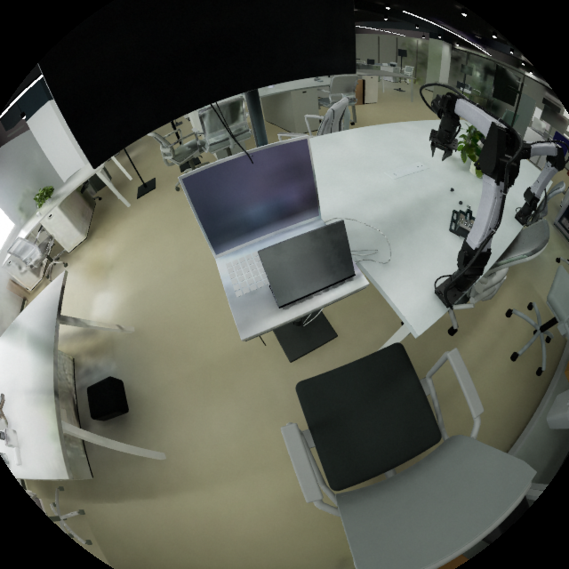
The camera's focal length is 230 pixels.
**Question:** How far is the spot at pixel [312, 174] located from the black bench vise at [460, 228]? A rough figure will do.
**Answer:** 0.59 m.

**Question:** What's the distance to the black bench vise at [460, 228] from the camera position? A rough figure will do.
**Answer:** 0.65 m.

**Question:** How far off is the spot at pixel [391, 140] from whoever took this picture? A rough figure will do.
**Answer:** 1.12 m.

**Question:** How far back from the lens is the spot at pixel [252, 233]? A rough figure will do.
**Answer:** 0.59 m.

